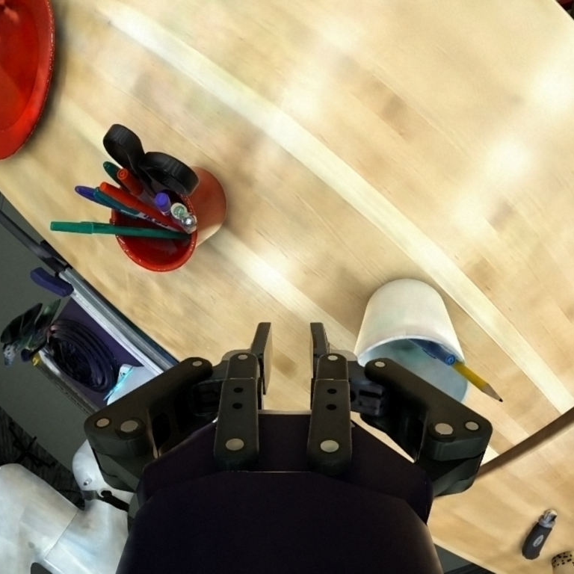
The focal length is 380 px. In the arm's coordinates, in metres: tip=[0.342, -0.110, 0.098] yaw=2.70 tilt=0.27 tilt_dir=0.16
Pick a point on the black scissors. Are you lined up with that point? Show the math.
Black scissors: pixel (153, 179)
Going straight down, the gripper lands at: (337, 231)
Error right in the picture ≈ -0.112 m
Error up in the picture ≈ 0.072 m
Picture right, in the arm's axes = (cos(yaw), sin(yaw)) = (cos(2.70), sin(2.70)) = (-0.904, 0.427)
Picture up, in the arm's axes = (-sin(yaw), cos(yaw)) = (-0.427, -0.904)
Move = error right * picture right + error up * picture up = -0.112 * (-0.904, 0.427) + 0.072 * (-0.427, -0.904) = (0.071, -0.113) m
Goal = tip + move = (0.342, -0.110) + (0.071, -0.113) = (0.413, -0.223) m
Length of the move = sqrt(0.071^2 + (-0.113)^2) = 0.133 m
Lined up (within 0.02 m)? 0.133 >= 0.02, so no
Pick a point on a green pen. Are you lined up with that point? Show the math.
Green pen: pixel (110, 229)
Going straight down, the gripper lands at: (337, 231)
Error right in the picture ≈ -0.188 m
Error up in the picture ≈ 0.022 m
Picture right, in the arm's axes = (cos(yaw), sin(yaw)) = (cos(2.70), sin(2.70)) = (-0.904, 0.427)
Picture up, in the arm's axes = (-sin(yaw), cos(yaw)) = (-0.427, -0.904)
Move = error right * picture right + error up * picture up = -0.188 * (-0.904, 0.427) + 0.022 * (-0.427, -0.904) = (0.161, -0.100) m
Goal = tip + move = (0.342, -0.110) + (0.161, -0.100) = (0.503, -0.210) m
Length of the move = sqrt(0.161^2 + (-0.100)^2) = 0.190 m
Lined up (within 0.02 m)? 0.190 >= 0.02, so no
